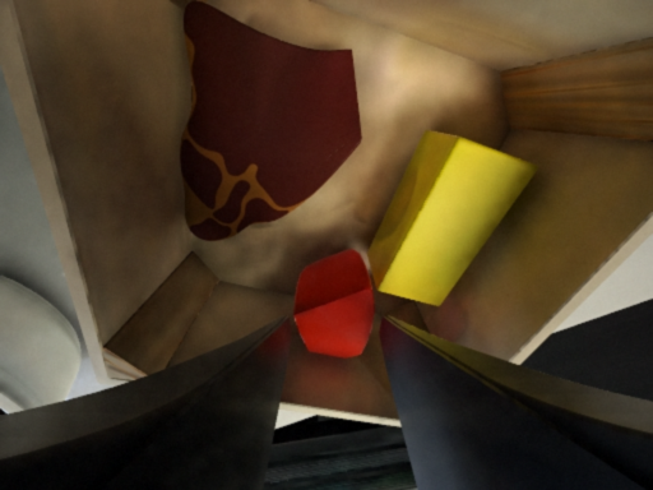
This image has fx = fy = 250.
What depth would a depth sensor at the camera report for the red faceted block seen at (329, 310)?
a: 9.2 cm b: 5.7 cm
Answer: a
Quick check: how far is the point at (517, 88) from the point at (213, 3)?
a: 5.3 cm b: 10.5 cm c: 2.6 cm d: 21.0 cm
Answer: b
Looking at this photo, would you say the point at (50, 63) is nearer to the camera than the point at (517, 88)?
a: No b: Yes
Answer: b
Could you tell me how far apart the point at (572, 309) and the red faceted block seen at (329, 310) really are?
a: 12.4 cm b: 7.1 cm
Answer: b
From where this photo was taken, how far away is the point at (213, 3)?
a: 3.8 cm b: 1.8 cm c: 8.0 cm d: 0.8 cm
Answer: c
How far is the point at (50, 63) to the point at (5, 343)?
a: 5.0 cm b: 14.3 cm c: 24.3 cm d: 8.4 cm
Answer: b
